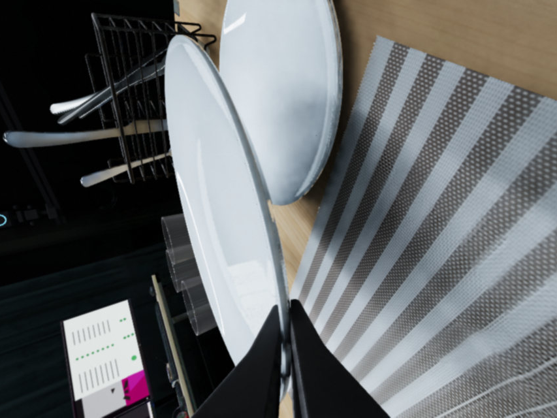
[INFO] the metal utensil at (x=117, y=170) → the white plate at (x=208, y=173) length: 26.5 cm.
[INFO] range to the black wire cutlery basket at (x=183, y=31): 36.9 cm.
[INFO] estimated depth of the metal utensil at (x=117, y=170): 38.7 cm.
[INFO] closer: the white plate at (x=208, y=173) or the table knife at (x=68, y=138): The white plate.
